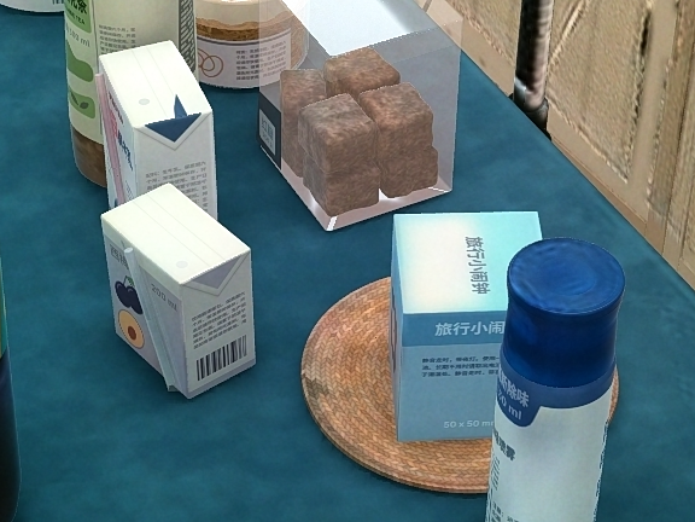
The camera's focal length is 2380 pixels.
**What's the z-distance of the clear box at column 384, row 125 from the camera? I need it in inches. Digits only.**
48.0

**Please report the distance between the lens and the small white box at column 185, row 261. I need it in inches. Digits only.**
43.5

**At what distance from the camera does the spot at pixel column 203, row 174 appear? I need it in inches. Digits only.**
46.5

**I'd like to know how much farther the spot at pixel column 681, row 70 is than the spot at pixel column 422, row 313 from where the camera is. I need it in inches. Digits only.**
41.5

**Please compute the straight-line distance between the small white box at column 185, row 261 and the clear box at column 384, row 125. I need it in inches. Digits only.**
6.4

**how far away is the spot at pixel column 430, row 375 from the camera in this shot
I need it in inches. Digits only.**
43.3

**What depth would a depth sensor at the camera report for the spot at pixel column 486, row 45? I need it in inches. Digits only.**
95.3

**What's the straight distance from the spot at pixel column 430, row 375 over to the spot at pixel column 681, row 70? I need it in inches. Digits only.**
42.7

